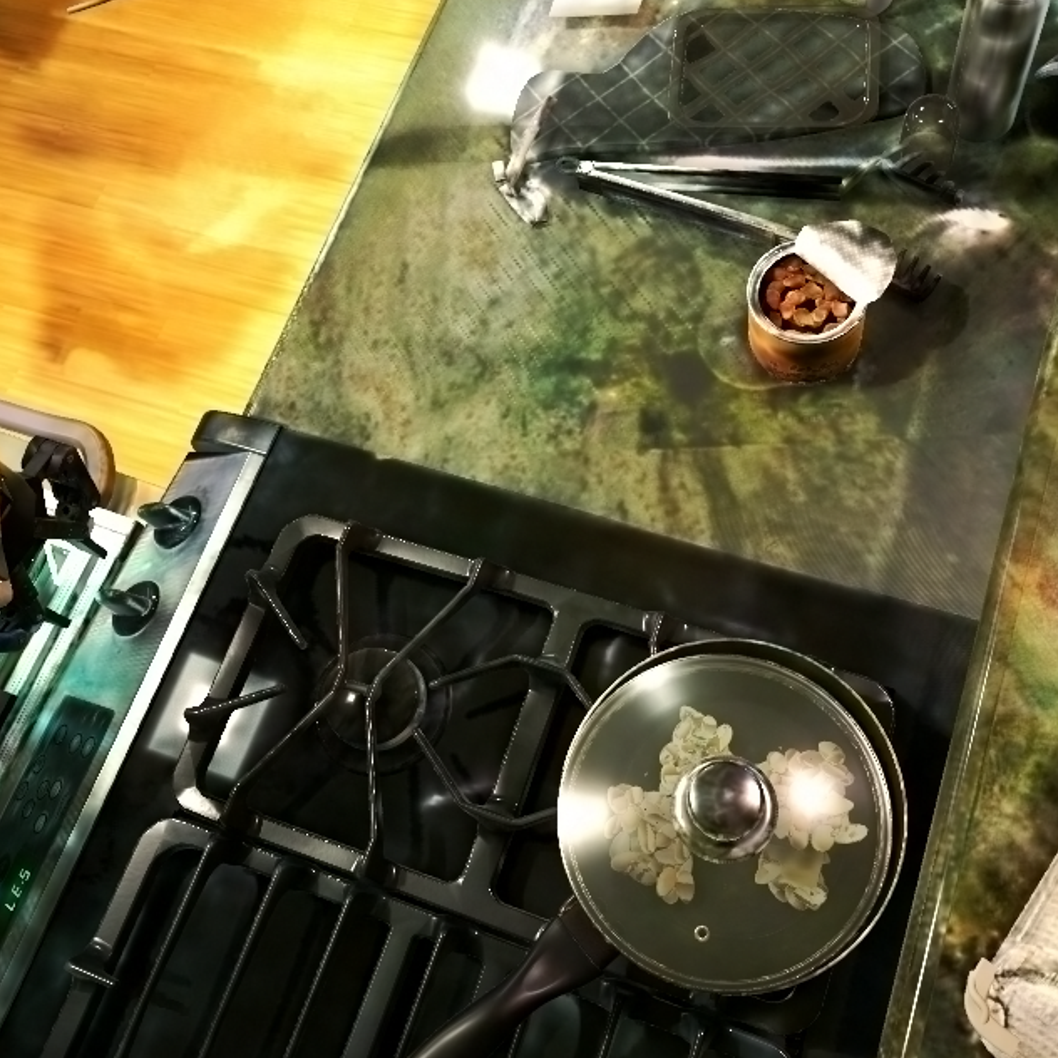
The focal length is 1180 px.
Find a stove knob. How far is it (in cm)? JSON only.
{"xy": [129, 616], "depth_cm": 89.6}
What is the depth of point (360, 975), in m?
0.769
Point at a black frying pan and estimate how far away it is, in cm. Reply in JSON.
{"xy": [496, 1013], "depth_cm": 64.4}
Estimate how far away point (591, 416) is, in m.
0.897
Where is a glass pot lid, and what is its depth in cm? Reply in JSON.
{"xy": [710, 765], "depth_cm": 64.8}
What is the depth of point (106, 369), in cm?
207.3
